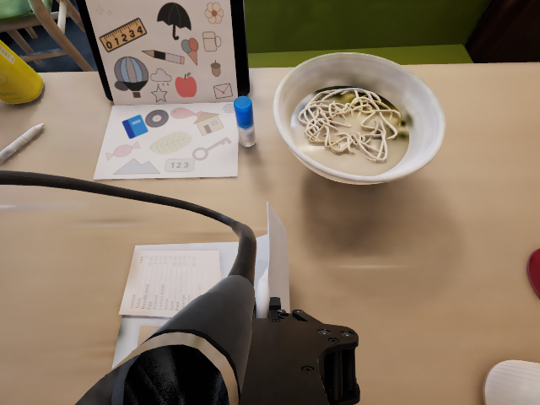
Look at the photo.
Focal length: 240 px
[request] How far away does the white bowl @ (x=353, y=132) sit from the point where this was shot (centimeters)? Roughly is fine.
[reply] 32 centimeters.
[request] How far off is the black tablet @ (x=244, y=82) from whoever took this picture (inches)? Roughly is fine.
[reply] It's 17 inches away.
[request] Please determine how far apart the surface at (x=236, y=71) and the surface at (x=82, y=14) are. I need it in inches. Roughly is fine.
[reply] Estimated: 10 inches.
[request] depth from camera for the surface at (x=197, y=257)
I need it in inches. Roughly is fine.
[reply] It's 12 inches away.
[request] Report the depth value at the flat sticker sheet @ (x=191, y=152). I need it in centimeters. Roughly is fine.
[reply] It's roughly 39 centimeters from the lens.
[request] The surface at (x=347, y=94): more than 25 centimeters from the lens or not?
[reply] yes
